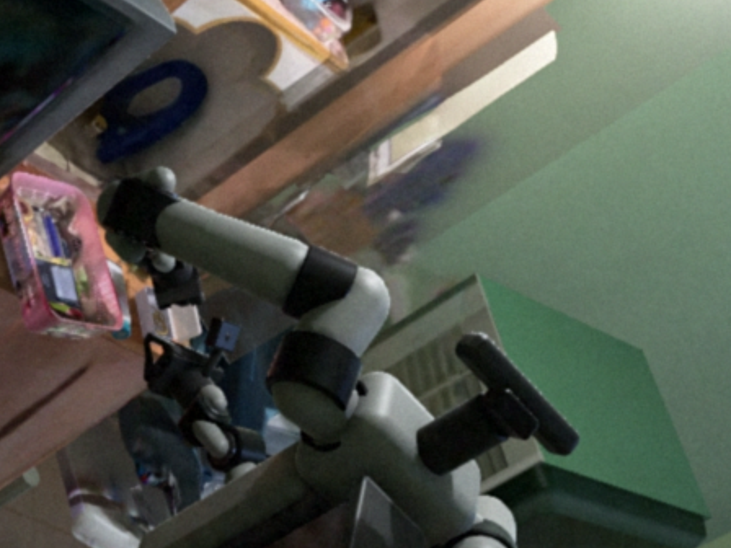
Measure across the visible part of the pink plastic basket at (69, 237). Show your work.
Physical span ≈ 24.2 cm
Edges: (31, 174), (79, 339)
Apparent span = sqrt((79 - 31)^2 + (339 - 174)^2) = 172 px
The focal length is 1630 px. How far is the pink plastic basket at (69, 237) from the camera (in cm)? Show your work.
Distance from the camera = focal length * physical span / apparent span = 1630 * 24.2 / 172 = 229.3 cm
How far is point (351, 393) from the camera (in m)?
1.80
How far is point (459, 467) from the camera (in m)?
1.81
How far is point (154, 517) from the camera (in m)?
2.72
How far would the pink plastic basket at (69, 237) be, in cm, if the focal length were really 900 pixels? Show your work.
Distance from the camera = focal length * physical span / apparent span = 900 * 24.2 / 172 = 126.6 cm
